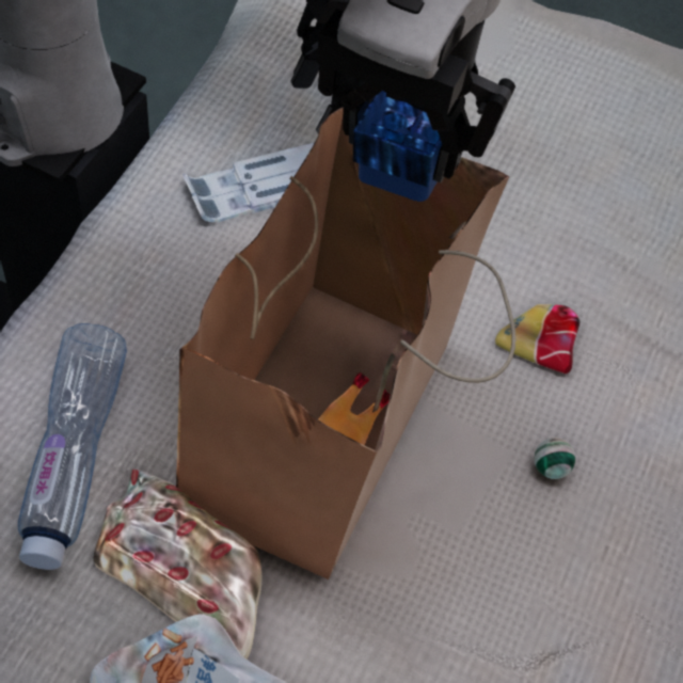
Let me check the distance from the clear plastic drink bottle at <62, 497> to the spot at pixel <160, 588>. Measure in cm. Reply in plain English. That's roughly 11.3 centimetres.
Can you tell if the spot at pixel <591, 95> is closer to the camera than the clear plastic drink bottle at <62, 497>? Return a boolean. false
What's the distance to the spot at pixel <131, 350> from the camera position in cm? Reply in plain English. Estimated at 116.8 centimetres.
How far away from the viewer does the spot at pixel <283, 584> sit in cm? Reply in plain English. Roughly 105.5 centimetres.
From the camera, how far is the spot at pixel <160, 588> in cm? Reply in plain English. It's roughly 102.4 centimetres from the lens.
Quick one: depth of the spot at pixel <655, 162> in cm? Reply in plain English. Somewhere near 135.5 centimetres.
